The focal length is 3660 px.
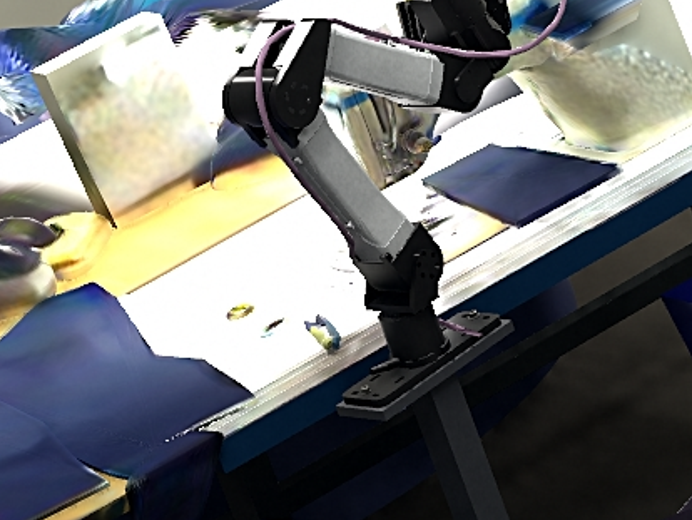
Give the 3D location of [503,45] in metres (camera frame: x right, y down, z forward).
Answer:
(0.176, -0.239, 4.083)

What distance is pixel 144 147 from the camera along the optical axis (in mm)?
4888

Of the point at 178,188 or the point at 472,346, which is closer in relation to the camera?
the point at 472,346

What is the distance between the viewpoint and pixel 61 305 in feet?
15.275

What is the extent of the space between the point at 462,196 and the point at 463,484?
52.5 centimetres

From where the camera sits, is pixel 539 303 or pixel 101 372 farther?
pixel 539 303

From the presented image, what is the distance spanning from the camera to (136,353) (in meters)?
4.394

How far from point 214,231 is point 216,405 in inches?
24.64

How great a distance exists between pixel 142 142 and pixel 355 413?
97.4 cm

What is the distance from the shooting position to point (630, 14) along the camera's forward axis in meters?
4.453

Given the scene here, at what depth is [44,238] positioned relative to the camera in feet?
15.836

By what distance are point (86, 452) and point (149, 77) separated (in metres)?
0.864

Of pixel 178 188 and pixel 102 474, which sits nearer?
pixel 102 474

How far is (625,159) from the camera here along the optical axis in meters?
4.441

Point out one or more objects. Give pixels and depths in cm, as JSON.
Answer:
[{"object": "grey board", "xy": [109, 82], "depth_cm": 485.4}]

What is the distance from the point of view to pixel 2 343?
15.083 feet

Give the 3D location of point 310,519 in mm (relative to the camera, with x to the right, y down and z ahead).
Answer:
(-55, 395, 5579)

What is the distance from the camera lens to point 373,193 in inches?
156.44
